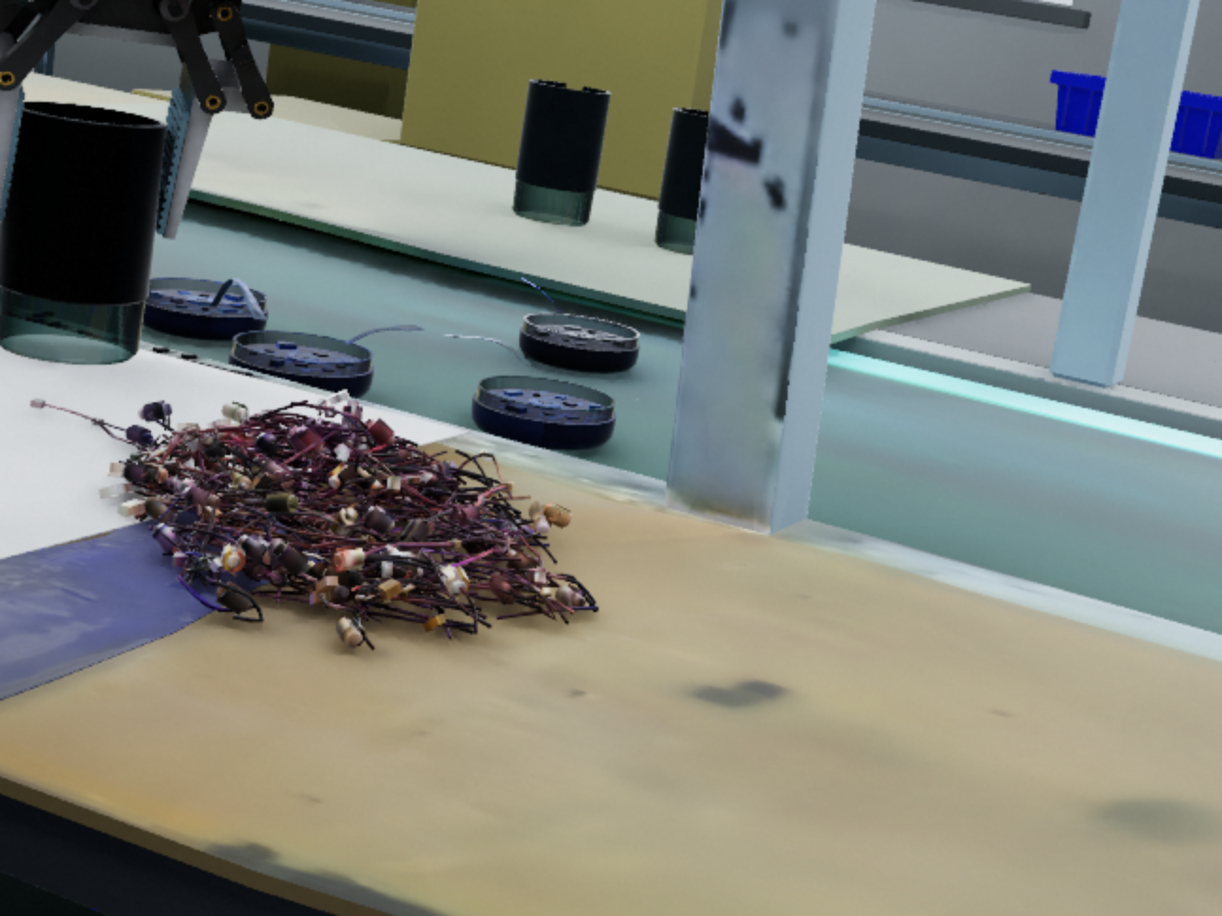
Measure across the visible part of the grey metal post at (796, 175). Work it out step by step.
Actual size ≈ 5.7 cm
Edge pixels: (704, 164), (851, 182)
Size in pixels = √((851 - 704)² + (182 - 164)²) = 148 px
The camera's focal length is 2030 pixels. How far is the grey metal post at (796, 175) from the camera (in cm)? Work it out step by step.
Distance = focal length · actual size / size in pixels = 2030 · 5.7 / 148 = 78.2 cm
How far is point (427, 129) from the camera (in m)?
2.958
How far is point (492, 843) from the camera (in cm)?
46.3
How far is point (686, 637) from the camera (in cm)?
63.0
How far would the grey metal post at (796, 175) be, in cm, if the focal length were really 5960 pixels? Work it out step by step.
Distance = focal length · actual size / size in pixels = 5960 · 5.7 / 148 = 229.5 cm
